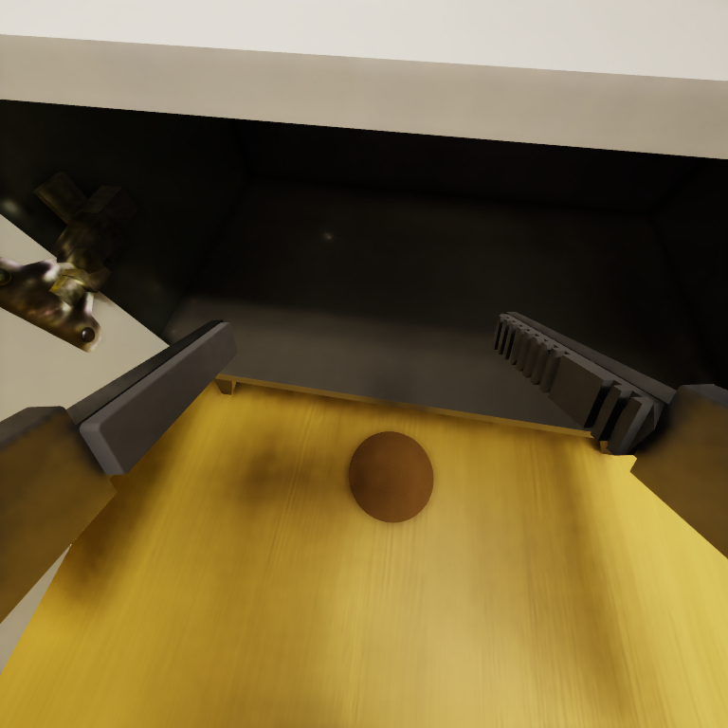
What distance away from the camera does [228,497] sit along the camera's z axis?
1.007 ft

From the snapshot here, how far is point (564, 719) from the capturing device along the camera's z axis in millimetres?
228

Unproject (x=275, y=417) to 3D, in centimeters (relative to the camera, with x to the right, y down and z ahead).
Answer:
(-11.3, 6.8, 34.8)

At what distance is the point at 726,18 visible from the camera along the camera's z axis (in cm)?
7.5

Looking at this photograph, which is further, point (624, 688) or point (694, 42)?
point (624, 688)

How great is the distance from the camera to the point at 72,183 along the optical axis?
160mm

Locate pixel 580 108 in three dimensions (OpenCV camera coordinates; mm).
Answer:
(52, -61, 65)

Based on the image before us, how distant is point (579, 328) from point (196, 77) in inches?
12.31

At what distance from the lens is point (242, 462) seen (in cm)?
32.4

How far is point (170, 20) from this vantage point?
7.5 cm

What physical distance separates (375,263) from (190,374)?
25.7 centimetres

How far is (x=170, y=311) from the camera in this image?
26.2 centimetres

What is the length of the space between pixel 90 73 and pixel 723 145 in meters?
0.165

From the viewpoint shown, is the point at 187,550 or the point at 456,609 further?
the point at 187,550

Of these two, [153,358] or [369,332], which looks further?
[369,332]

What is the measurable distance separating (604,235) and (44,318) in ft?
1.617

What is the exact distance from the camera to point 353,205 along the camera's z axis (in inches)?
13.28
